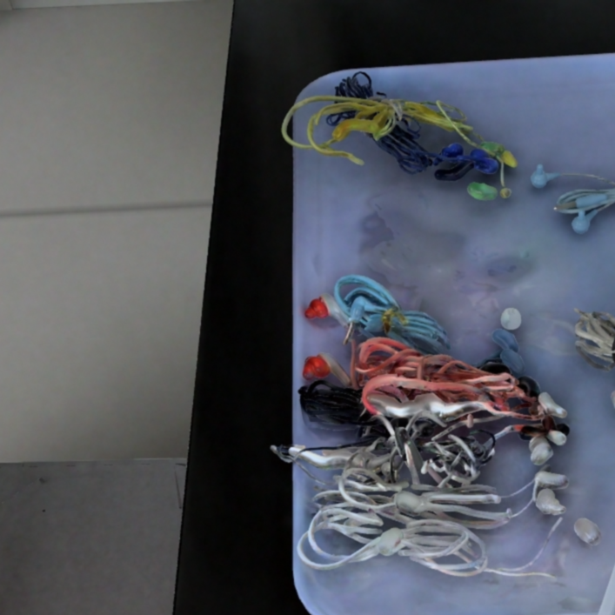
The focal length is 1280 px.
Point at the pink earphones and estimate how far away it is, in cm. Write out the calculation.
Pixel: (479, 393)
Endpoints: (309, 356), (537, 420)
Apparent size = sqrt((537 - 309)**2 + (420 - 356)**2) = 237 px
True size ~ 11.8 cm
Depth = focal length * true size / apparent size = 1280 * 11.8 / 237 = 63.7 cm
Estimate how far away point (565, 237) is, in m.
0.697
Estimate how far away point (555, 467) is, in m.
0.607
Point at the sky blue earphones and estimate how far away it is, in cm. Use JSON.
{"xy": [391, 324], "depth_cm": 63.5}
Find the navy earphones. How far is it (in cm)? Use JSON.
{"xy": [446, 153], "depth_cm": 71.6}
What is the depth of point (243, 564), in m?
0.579
